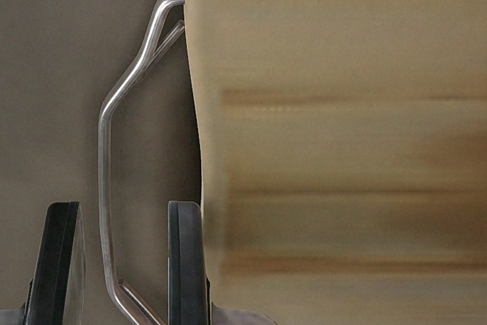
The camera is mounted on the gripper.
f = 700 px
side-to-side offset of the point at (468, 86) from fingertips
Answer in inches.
right: 2.6 in

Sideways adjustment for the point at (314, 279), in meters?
right: 0.043 m

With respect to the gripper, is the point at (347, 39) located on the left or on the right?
right

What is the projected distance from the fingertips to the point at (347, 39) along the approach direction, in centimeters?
0.7 cm

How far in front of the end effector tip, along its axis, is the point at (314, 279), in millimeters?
6 mm

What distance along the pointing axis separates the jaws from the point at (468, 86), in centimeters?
0.7 cm

